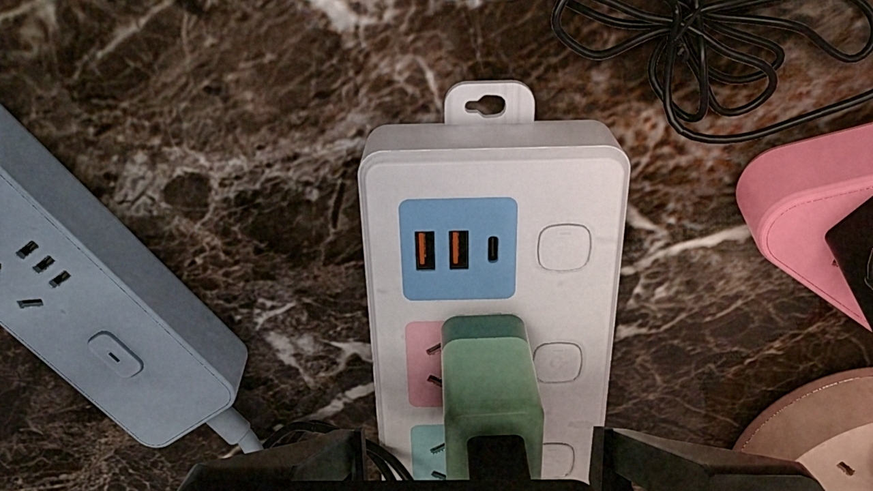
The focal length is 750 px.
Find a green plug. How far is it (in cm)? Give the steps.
Position in the image: (485, 443)
Edges: (442, 399), (540, 395)
Span in pixels = √((540 - 442)² + (399 - 395)²) = 98 px
Real span ≈ 2.6 cm
Depth = focal length × real span / span in pixels = 750 × 2.6 / 98 = 19.9 cm
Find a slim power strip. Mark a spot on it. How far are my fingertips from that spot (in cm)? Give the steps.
Where the fingertips would meet: pixel (479, 451), depth ≈ 20.3 cm
Slim power strip: pixel (52, 248), depth ≈ 22.7 cm
Forward = object depth - fingertip depth = 22.7 - 20.3 = 2.4 cm
Right of the fingertips ≈ -12.7 cm
Down from the fingertips ≈ -5.5 cm
Total distance = √(forward² + right² + down²) = √(2.4² + (-12.7)² + (-5.5)²) = 14.0 cm
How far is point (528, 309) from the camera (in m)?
0.233
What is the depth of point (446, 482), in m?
0.123
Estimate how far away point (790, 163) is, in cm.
22.5
